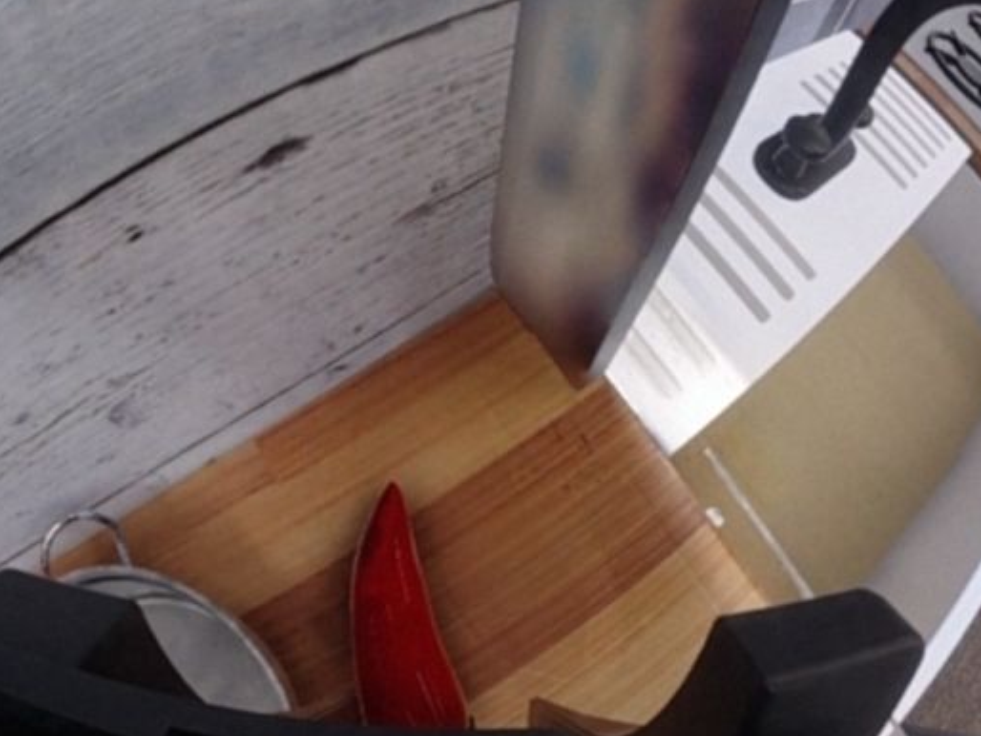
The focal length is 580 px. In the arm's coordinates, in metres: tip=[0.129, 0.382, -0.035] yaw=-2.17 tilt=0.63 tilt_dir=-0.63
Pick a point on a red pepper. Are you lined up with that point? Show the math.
Red pepper: at (392, 622)
Where the gripper would land if it went straight down: (444, 696)
Gap right in the picture ≈ -0.014 m
Gap up in the picture ≈ 0.026 m
Picture right, in the arm's axes = (cos(yaw), sin(yaw)) = (cos(-2.17), sin(-2.17)) = (-0.564, -0.826)
Picture up, in the arm's axes = (-sin(yaw), cos(yaw)) = (0.826, -0.564)
Move = gap right × picture right + gap up × picture up = -0.014 × (-0.564, -0.826) + 0.026 × (0.826, -0.564) = (0.029, -0.003) m
New position = tip + move = (0.129, 0.382) + (0.029, -0.003) = (0.158, 0.379) m
Length of the move = √(0.029² + (-0.003)²) = 0.029 m
Lined up (within 0.02 m)? 0.029 ≥ 0.02, so no
